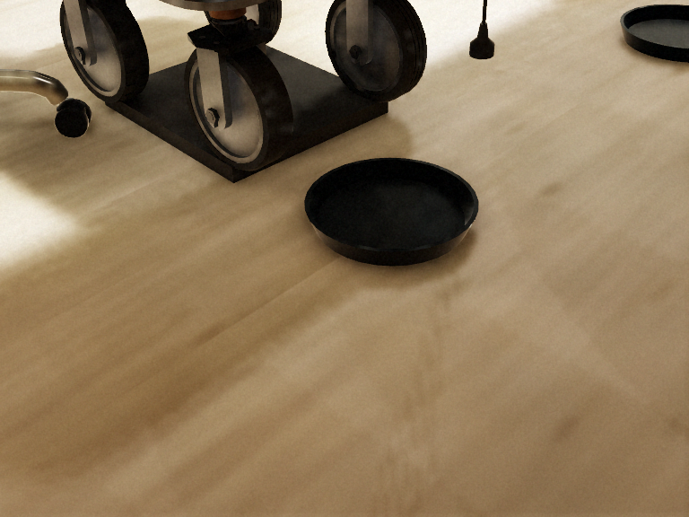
1. How far away from the viewer does the power cable near (485, 44) sit (cm)? Reply in plain English.
The power cable near (485, 44) has a depth from the camera of 112.0 cm.
2. If I'm looking through this camera, how far away is point (183, 433) (cm)? Reply in plain English.
From the lens, point (183, 433) is about 80.3 cm away.
3. How far does the power cable near (485, 44) sit from the dark round pan near (428, 221) (cm)? Reply in plain English.
In the real scene, the dark round pan near (428, 221) and the power cable near (485, 44) are separated by 25.6 cm, point to point.
4. For the log: distance between point (126, 100) and point (171, 47) (cm)? Reply in plain English.
A string stretched from point (126, 100) to point (171, 47) would measure 28.2 cm.
